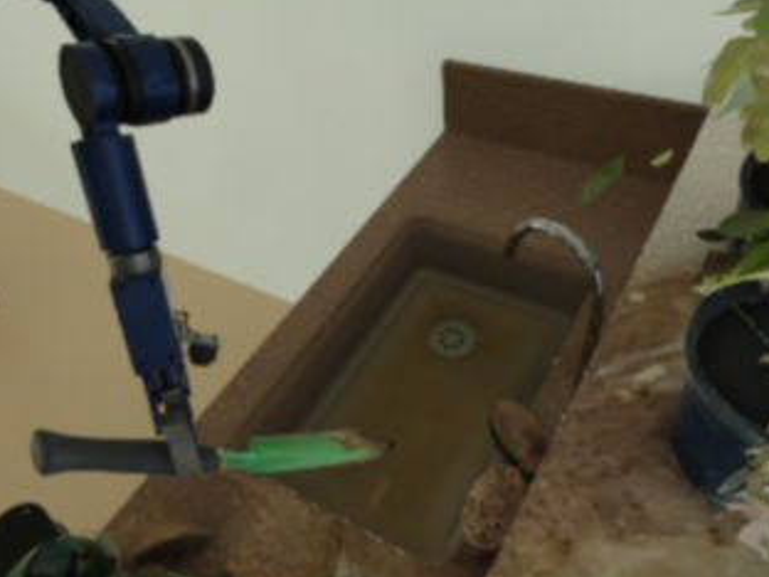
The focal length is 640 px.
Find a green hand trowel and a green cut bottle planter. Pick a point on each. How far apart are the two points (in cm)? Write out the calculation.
Green hand trowel: pixel (361, 447), depth ~ 66.9 cm
Green cut bottle planter: pixel (87, 570), depth ~ 67.6 cm
Offset in the image plane ~ 31.7 cm
Depth offset = 67.6 - 66.9 = 0.7 cm
Straight-line distance = sqrt(offset in the image plane**2 + depth offset**2) = sqrt(31.7**2 + 0.7**2) = 31.7 cm
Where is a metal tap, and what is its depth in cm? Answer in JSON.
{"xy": [511, 242], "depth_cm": 81.7}
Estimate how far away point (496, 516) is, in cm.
76.1
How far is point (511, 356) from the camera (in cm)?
110.3
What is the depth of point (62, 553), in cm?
68.5
